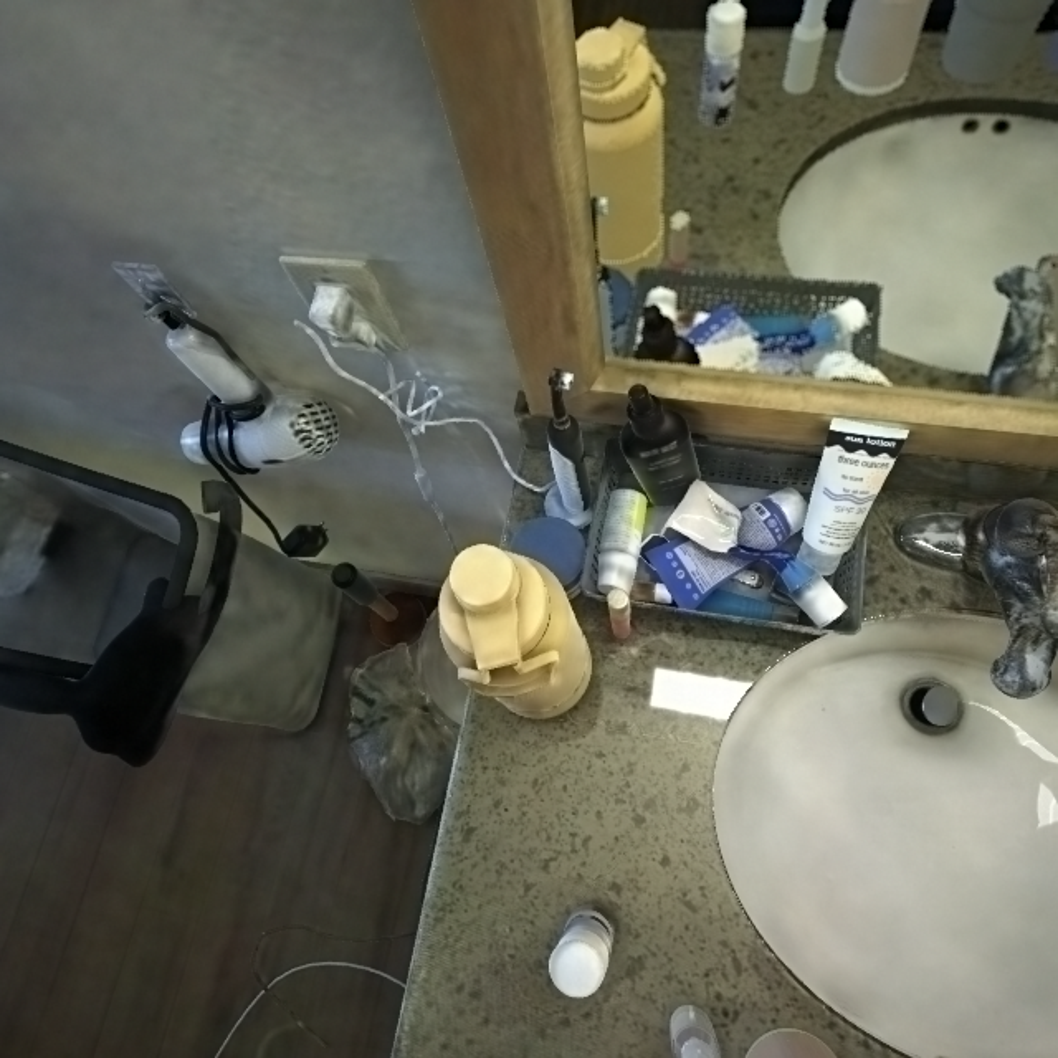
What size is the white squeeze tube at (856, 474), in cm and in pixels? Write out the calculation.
True size: about 11.2 cm
Edge pixels: (835, 553), (870, 425)
Size in the image = sqrt((870 - 835)^2 + (553 - 425)^2) = 133 px
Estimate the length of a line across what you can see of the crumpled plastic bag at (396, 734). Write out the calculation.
True size: about 30.4 cm
Edge pixels: (360, 666), (436, 809)
Size in the image = sqrt((436 - 360)^2 + (809 - 666)^2) = 162 px
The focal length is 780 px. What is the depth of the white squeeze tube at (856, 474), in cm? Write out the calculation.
Distance = focal length * true size / size in the image = 780 * 11.2 / 133 = 65.7 cm
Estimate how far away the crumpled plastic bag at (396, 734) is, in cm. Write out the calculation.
Distance = focal length * true size / size in the image = 780 * 30.4 / 162 = 146.4 cm
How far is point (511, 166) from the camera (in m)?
0.432
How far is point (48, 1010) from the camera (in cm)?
145.8
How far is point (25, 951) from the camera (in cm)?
150.1
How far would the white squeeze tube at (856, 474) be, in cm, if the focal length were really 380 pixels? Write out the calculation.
Distance = focal length * true size / size in the image = 380 * 11.2 / 133 = 32.0 cm
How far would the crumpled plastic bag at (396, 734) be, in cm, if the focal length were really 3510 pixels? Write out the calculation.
Distance = focal length * true size / size in the image = 3510 * 30.4 / 162 = 658.7 cm
